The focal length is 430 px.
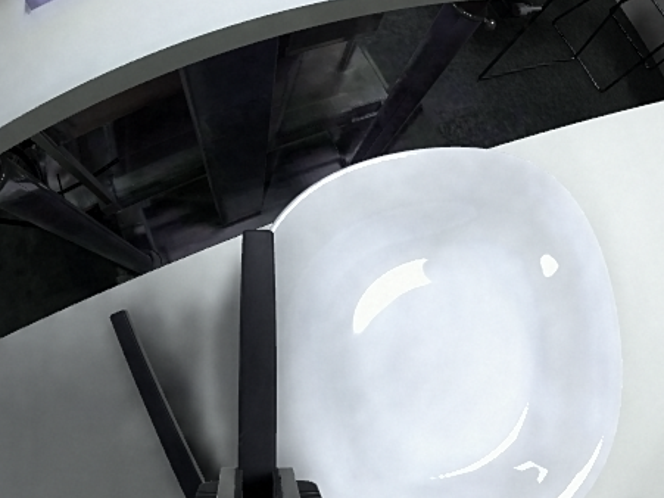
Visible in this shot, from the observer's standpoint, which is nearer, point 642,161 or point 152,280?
point 152,280

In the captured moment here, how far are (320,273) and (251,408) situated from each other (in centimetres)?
8.6

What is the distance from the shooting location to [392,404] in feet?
0.684

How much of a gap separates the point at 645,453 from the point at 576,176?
21.4 cm

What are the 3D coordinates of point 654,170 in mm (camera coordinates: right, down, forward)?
(276, -76, 292)

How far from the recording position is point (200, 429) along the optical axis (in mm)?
193

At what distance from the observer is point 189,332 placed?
0.201 meters

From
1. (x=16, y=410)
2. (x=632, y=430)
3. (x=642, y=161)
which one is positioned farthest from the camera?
(x=642, y=161)

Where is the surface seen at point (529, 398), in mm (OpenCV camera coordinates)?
(120, 82, 224)

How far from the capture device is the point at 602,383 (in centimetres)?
20.5

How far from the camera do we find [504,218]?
22.2cm

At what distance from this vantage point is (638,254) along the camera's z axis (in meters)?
0.271

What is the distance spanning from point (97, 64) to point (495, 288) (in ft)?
0.830

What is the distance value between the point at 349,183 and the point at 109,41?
0.516 feet

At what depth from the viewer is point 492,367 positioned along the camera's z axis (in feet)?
0.735

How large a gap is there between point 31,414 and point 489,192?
27.1 cm

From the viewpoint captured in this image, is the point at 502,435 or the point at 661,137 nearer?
the point at 502,435

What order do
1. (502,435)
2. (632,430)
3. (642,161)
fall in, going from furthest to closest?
(642,161), (632,430), (502,435)

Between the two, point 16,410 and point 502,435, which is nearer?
point 16,410

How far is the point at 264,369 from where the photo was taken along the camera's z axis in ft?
0.415

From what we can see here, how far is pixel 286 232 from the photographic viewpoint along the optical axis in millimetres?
181

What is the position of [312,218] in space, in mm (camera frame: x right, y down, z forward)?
(-8, -13, 186)
